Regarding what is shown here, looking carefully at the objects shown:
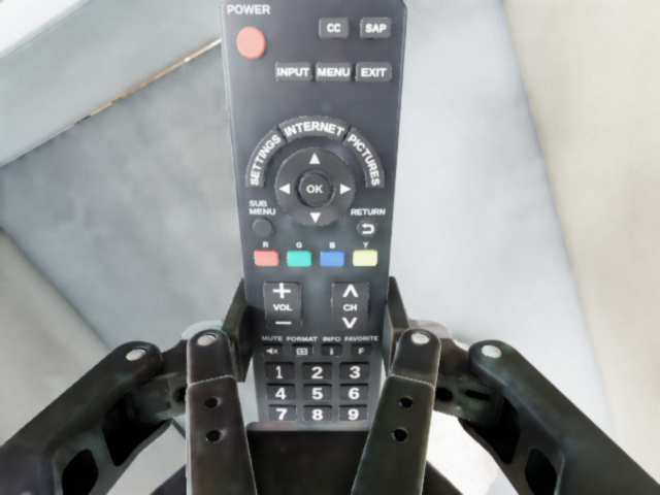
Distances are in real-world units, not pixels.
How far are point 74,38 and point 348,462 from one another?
0.181 m

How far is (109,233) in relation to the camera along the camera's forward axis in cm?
33.9

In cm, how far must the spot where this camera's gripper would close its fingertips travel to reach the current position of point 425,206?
19.5

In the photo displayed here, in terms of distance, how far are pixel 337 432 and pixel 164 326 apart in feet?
1.087

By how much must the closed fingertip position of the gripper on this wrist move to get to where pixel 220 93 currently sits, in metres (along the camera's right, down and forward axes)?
(-0.077, -0.134, 0.131)

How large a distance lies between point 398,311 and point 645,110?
163mm

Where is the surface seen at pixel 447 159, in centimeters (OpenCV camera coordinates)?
(9.3, -7.0, 31.6)

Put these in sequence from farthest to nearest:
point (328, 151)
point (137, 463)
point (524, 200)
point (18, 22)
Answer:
point (137, 463) → point (524, 200) → point (18, 22) → point (328, 151)

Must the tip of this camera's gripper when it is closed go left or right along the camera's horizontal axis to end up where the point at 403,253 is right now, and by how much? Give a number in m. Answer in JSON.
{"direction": "right", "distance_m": 0.069}

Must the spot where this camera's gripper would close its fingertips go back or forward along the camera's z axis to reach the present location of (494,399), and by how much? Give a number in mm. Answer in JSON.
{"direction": "back", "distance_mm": 56}

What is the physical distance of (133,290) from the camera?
36.2 centimetres

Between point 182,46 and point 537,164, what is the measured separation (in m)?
0.276

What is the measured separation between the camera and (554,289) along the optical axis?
0.365 meters

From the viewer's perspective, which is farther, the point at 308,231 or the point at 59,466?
the point at 308,231

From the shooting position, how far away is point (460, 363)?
114 millimetres

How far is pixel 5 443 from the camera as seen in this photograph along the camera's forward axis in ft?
0.274

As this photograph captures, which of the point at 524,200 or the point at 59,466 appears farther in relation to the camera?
the point at 524,200

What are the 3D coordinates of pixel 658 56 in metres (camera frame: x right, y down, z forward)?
(0.138, -0.080, 0.167)

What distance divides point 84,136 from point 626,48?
0.349 m

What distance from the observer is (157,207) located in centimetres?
33.0

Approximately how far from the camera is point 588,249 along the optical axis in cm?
30.9

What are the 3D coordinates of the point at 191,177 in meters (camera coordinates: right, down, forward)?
(-0.112, -0.056, 0.321)

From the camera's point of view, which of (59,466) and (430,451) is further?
(430,451)

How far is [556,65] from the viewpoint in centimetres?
24.3

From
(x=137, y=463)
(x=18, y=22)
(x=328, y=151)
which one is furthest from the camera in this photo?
(x=137, y=463)

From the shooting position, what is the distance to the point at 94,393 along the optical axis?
0.097m

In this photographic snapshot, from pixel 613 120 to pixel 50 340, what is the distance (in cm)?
43.2
